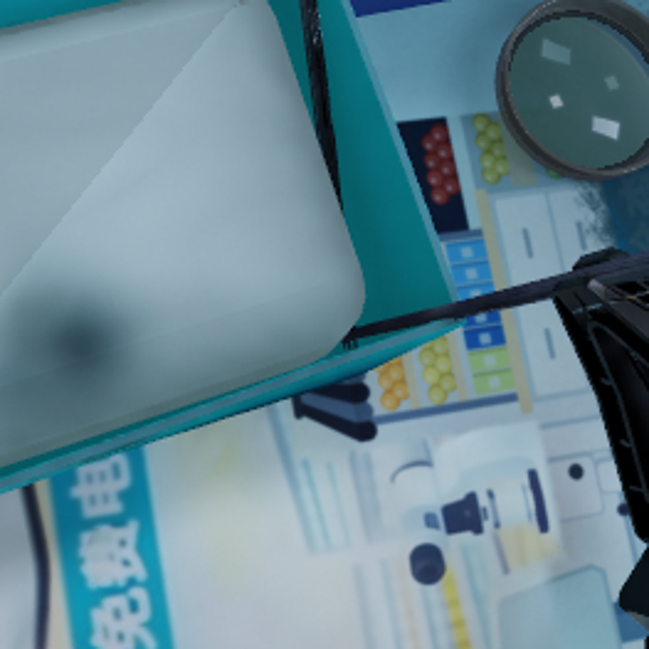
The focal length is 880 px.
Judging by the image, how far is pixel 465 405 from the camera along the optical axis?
39.5cm

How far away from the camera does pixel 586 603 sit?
0.393 metres

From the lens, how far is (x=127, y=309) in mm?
279

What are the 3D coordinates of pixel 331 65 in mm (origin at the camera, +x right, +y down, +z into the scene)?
(1, -89, 308)

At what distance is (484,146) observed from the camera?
42.1 cm

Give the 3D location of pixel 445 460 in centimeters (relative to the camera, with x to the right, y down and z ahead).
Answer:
(5.1, 5.9, 38.9)

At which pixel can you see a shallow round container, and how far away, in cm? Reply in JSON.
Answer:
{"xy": [576, 104], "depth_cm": 43.3}

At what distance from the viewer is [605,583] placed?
15.62 inches

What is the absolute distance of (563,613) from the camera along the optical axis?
39.0 cm

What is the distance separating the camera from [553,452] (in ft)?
1.318

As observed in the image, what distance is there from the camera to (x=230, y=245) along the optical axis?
0.291 metres
